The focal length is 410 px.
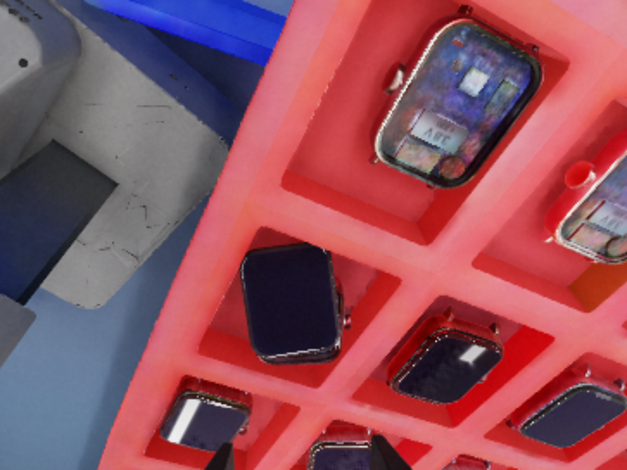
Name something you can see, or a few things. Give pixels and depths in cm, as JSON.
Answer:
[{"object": "smartwatch component", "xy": [284, 306], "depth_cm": 14.6}]

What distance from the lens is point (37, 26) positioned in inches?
18.36

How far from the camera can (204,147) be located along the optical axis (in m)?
0.655

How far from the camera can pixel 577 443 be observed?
219mm

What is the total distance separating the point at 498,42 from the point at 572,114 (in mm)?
30

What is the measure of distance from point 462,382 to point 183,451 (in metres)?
0.140

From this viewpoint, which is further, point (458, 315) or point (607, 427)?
point (607, 427)

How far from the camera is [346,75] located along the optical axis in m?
0.119

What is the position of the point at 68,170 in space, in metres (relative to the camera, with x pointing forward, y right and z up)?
(0.616, -0.387, 0.103)

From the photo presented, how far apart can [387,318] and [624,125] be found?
9.9 centimetres

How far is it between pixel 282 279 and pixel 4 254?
1.543ft

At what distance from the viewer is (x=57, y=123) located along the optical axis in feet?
2.036

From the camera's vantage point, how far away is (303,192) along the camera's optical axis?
0.127m

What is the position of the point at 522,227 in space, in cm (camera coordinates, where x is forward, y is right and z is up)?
(15.3, 7.5, 0.3)

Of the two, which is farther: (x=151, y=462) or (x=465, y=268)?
(x=151, y=462)

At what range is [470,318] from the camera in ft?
0.586

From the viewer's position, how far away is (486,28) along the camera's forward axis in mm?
104

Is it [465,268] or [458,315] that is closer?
[465,268]
